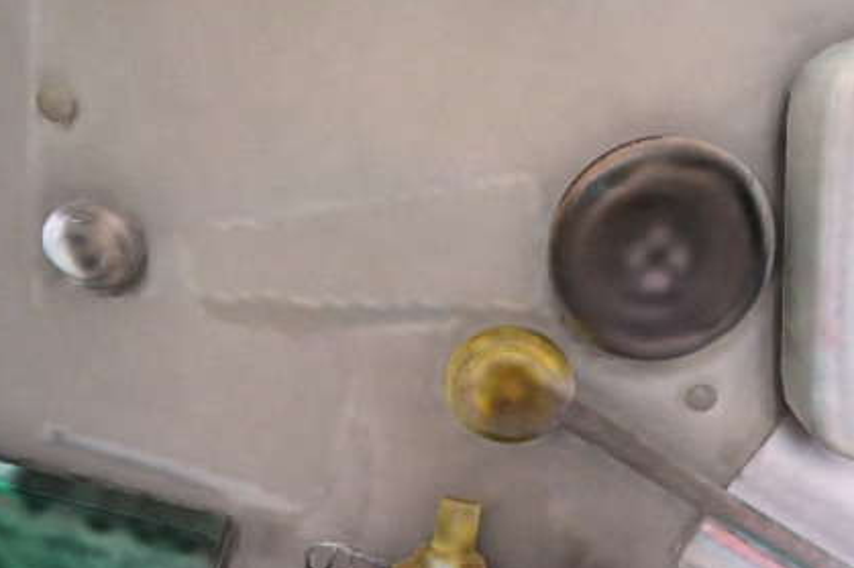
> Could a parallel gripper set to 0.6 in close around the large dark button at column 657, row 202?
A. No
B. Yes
A
